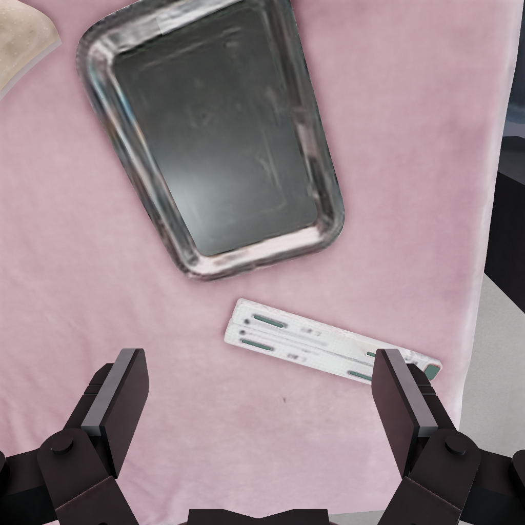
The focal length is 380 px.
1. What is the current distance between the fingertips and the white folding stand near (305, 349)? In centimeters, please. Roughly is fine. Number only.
34
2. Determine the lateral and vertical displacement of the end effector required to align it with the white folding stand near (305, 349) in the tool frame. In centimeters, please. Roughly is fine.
5 right, then 20 down
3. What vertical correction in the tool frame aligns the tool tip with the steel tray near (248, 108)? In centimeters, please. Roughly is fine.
8 up
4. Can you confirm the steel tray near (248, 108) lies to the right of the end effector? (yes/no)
no
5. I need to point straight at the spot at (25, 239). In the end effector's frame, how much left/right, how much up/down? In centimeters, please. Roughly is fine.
26 left, then 6 down
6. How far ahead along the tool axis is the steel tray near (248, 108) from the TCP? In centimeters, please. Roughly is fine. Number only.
26
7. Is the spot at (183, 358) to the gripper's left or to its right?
left
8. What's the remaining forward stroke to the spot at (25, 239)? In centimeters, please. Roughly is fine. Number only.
27
